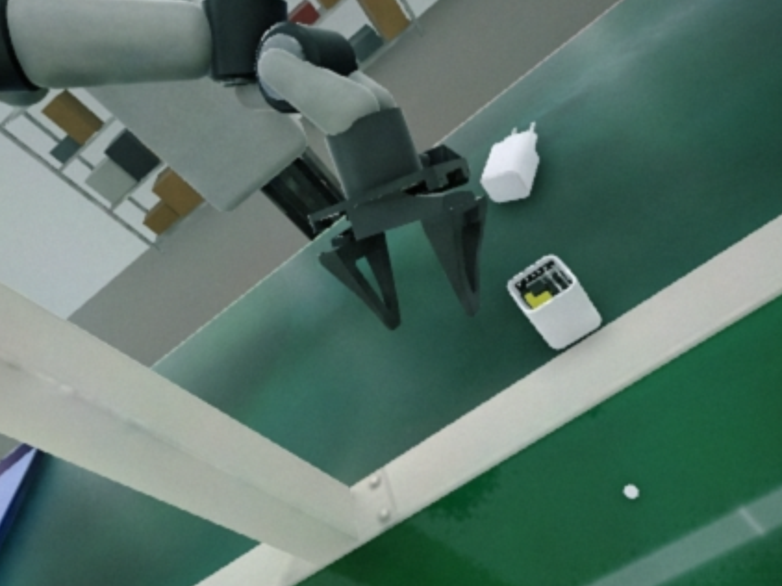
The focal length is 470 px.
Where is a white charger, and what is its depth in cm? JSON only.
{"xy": [504, 160], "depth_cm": 42.9}
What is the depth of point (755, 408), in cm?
23.9
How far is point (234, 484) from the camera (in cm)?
26.0
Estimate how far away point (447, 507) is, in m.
0.304
